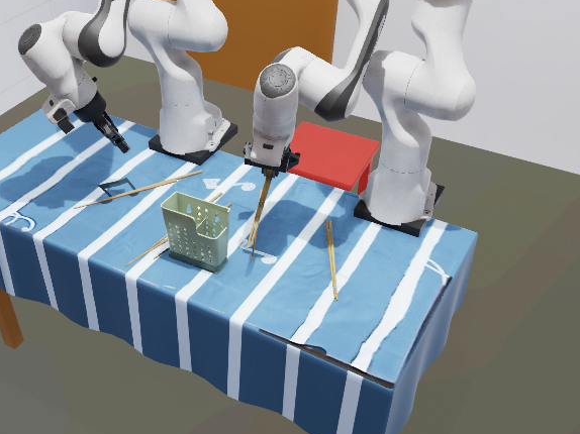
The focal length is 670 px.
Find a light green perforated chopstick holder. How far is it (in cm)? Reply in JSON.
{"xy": [189, 237], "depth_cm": 145.6}
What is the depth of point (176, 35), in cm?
161.2
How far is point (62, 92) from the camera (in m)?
1.431
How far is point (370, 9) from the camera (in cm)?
126.5
